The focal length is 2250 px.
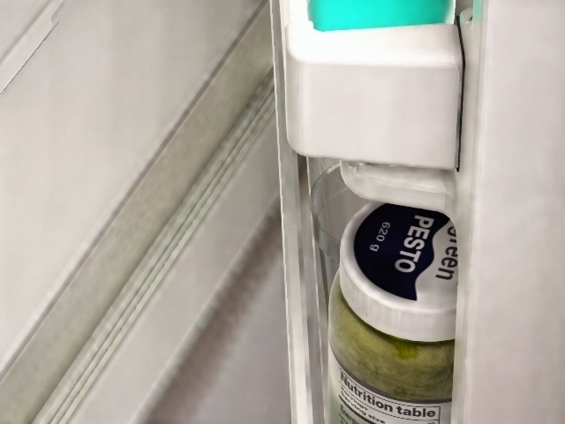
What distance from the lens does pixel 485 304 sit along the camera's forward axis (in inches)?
33.07

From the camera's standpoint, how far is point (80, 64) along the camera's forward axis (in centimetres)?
131.4

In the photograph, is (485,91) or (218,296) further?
(218,296)

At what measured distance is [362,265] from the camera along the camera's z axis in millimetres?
941

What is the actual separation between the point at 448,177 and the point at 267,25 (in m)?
0.54

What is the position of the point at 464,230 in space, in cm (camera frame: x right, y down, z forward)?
(6.7, 0.7, 82.6)

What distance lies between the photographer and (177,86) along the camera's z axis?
4.260 ft

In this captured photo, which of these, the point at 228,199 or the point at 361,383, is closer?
the point at 361,383

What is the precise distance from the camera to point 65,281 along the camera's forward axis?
1.20 m

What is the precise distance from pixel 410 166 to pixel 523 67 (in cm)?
9.0

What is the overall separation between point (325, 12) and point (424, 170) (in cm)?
7.1

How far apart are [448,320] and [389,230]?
5.2 centimetres

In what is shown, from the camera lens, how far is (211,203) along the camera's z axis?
1.31m

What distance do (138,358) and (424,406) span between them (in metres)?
0.30

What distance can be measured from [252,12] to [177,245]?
0.15m

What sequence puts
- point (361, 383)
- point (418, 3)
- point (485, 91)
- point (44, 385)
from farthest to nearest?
point (44, 385)
point (361, 383)
point (418, 3)
point (485, 91)

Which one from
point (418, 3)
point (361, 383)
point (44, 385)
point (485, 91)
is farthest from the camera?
point (44, 385)

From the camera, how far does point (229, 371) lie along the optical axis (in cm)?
131.5

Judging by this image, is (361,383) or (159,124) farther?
(159,124)

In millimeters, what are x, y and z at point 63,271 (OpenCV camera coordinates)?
(-117, 32, 1198)

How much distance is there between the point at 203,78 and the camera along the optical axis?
1304 millimetres

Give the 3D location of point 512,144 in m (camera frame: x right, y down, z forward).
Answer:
(0.080, -0.023, 0.780)

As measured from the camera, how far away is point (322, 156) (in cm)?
83.3
